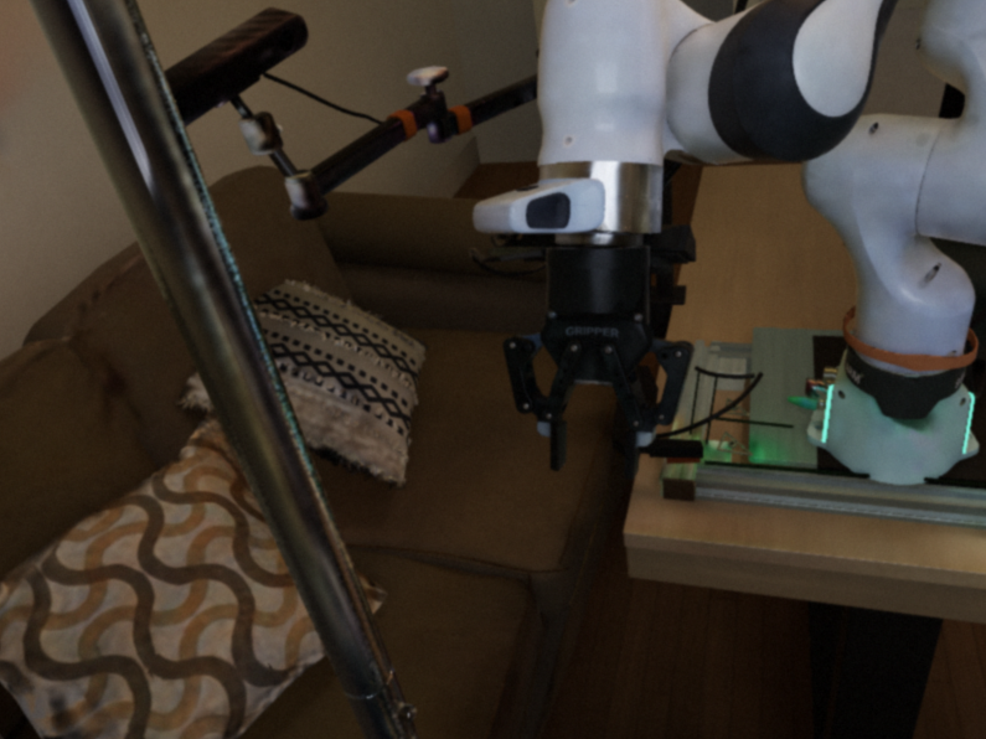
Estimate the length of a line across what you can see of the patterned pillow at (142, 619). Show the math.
True size ≈ 37.7 cm
Edge pixels: (69, 526), (237, 738)
Size in the image = sqrt((237 - 69)^2 + (738 - 526)^2) = 270 px
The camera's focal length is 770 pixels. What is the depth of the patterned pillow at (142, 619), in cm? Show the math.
Depth = focal length * true size / size in the image = 770 * 37.7 / 270 = 107.5 cm
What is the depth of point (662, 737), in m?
1.449
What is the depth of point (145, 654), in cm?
97.7
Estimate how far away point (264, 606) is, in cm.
105.8
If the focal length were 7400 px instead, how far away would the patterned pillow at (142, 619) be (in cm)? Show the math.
Depth = focal length * true size / size in the image = 7400 * 37.7 / 270 = 1033.3 cm
